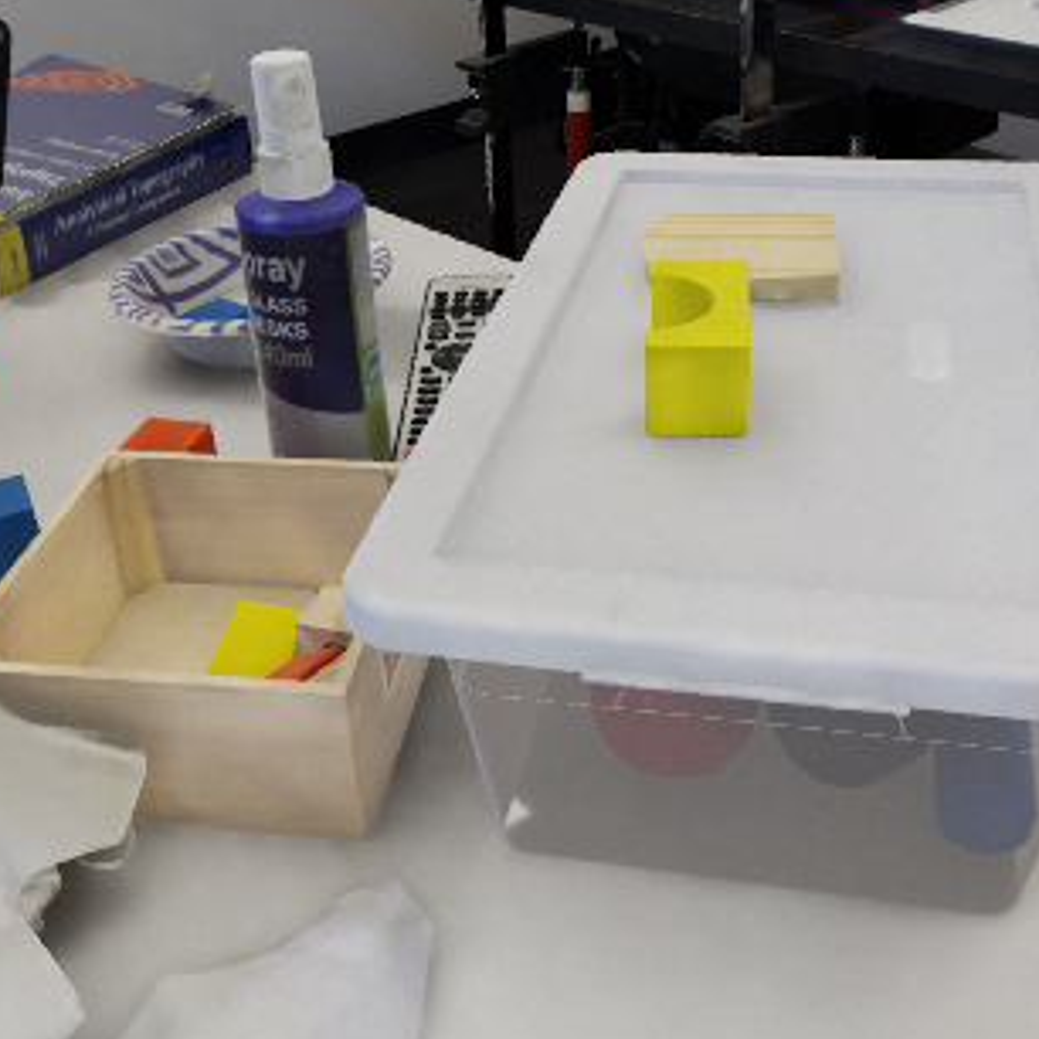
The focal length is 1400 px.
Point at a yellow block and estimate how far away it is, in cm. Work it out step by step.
Pixel: (687, 402)
Edges: (645, 346), (750, 346)
Apparent span = 750 − 645 = 105 px
True span ≈ 2.9 cm
Distance = focal length × true span ÷ apparent span = 1400 × 2.9 ÷ 105 = 38.7 cm
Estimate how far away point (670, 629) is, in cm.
32.2
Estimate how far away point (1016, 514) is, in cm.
36.2
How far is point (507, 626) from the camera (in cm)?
33.0
